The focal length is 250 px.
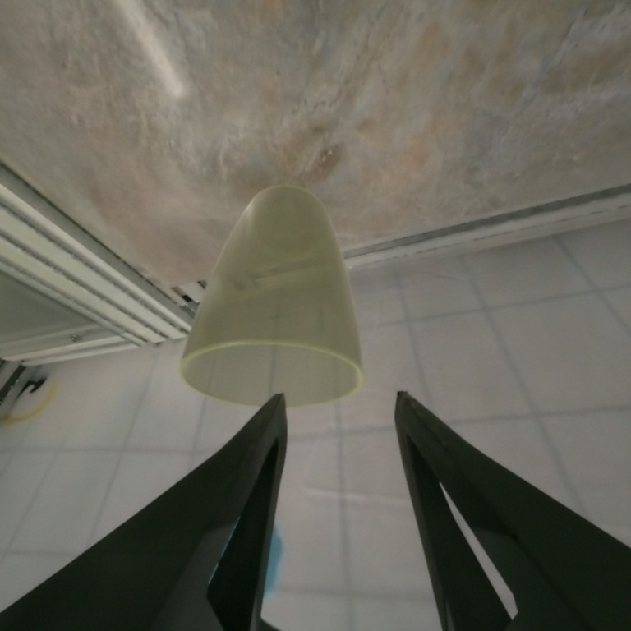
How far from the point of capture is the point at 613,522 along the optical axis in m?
0.133

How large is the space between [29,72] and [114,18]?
0.049 m

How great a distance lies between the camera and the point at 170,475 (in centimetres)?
21.9

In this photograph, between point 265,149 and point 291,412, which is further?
point 291,412

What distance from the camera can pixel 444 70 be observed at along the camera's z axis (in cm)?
10.8

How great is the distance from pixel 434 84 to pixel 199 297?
0.234m

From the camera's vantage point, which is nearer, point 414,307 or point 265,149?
point 265,149

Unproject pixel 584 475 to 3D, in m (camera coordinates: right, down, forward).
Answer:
(0.157, 0.093, 0.146)

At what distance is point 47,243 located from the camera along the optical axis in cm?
18.3

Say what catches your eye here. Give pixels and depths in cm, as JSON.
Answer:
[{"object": "pale green cup", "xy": [298, 284], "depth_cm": 9.1}]

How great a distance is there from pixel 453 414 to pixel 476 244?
16.1cm

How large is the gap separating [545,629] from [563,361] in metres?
0.210

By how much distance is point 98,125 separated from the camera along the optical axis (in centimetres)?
12.3

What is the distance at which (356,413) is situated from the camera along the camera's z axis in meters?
0.202

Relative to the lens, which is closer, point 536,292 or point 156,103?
point 156,103

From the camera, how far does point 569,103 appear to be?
0.387 feet

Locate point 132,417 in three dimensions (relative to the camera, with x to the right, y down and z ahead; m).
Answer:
(-0.194, 0.109, 0.265)

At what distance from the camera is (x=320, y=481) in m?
0.183
